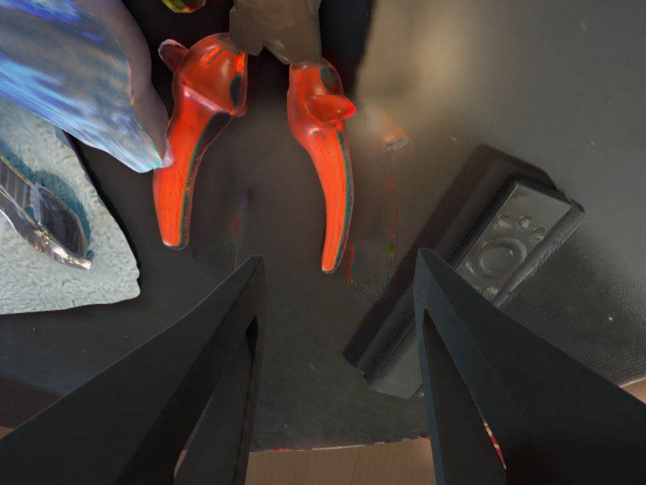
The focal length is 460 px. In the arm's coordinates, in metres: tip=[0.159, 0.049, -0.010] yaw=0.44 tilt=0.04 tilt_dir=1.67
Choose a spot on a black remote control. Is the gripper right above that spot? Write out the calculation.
Black remote control: at (509, 230)
Going straight down, the gripper lands at: (338, 134)
Error right in the image ≈ 0.081 m
Error up in the image ≈ -0.053 m
Image right, in the arm's axes = (cos(yaw), sin(yaw)) = (cos(0.44), sin(0.44)) = (0.905, 0.426)
Image up, in the arm's axes = (-sin(yaw), cos(yaw)) = (-0.426, 0.905)
Move = error right * image right + error up * image up = 0.081 * (0.905, 0.426) + (-0.053) * (-0.426, 0.905) = (0.096, -0.013) m
New position = tip + move = (0.159, 0.049) + (0.096, -0.013) = (0.255, 0.036) m
Length of the move = sqrt(0.096^2 + (-0.013)^2) = 0.097 m
Lined up (within 0.02 m)? 0.097 >= 0.02, so no
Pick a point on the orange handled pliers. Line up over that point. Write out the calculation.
Orange handled pliers: at (197, 85)
Going straight down, the gripper lands at: (338, 134)
Error right in the image ≈ -0.052 m
Error up in the image ≈ 0.020 m
Image right, in the arm's axes = (cos(yaw), sin(yaw)) = (cos(0.44), sin(0.44)) = (0.905, 0.426)
Image up, in the arm's axes = (-sin(yaw), cos(yaw)) = (-0.426, 0.905)
Move = error right * image right + error up * image up = -0.052 * (0.905, 0.426) + 0.020 * (-0.426, 0.905) = (-0.056, -0.004) m
New position = tip + move = (0.159, 0.049) + (-0.056, -0.004) = (0.103, 0.045) m
Length of the move = sqrt((-0.056)^2 + (-0.004)^2) = 0.056 m
Lined up before moving (within 0.02 m)? 0.056 >= 0.02, so no
